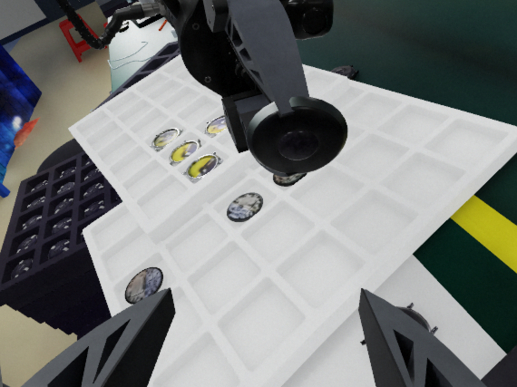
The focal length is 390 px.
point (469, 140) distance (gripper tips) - 0.418 metres
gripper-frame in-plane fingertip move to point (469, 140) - right 0.225 metres / down 0.091 metres
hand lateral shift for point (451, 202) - right 0.171 metres
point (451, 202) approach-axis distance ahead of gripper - 0.238 metres
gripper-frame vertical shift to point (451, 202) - down 0.114 metres
